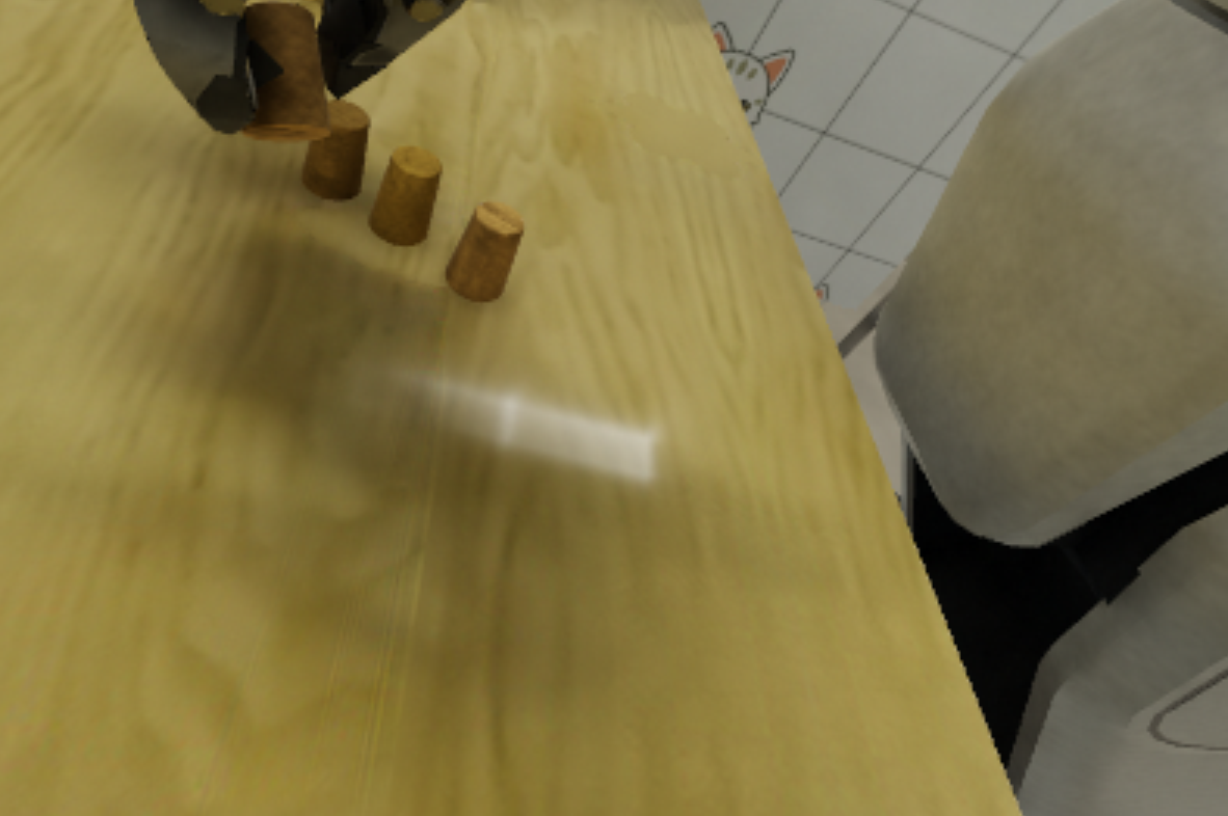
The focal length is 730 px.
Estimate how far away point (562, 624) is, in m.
0.19
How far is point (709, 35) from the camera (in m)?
0.54
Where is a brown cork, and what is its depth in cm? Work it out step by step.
Location: (406, 204)
Opposite edges: (392, 242), (423, 149)
Apparent span = √((423 − 392)² + (242 − 149)²) = 98 px
True span ≈ 3.4 cm
Depth = focal length × true span / apparent span = 730 × 3.4 / 98 = 25.3 cm
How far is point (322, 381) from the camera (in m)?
0.21
